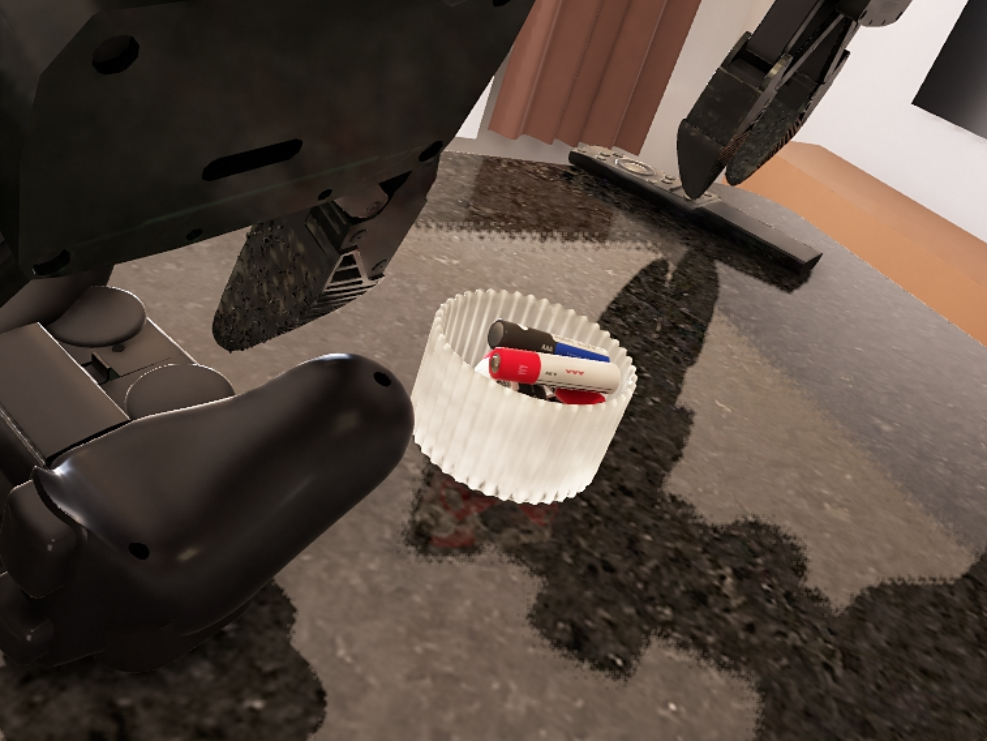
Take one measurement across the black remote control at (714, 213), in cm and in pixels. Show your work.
Physical span ≈ 16.4 cm
Opposite edges: (579, 147), (816, 264)
Apparent span = √((816 - 579)² + (264 - 147)²) = 264 px
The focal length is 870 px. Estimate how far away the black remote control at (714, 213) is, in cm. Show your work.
Depth = focal length × physical span / apparent span = 870 × 16.4 / 264 = 54.0 cm
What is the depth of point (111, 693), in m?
0.191
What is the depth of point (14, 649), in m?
0.180
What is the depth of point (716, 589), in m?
0.263
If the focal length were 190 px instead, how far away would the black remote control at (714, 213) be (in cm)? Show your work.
Depth = focal length × physical span / apparent span = 190 × 16.4 / 264 = 11.8 cm
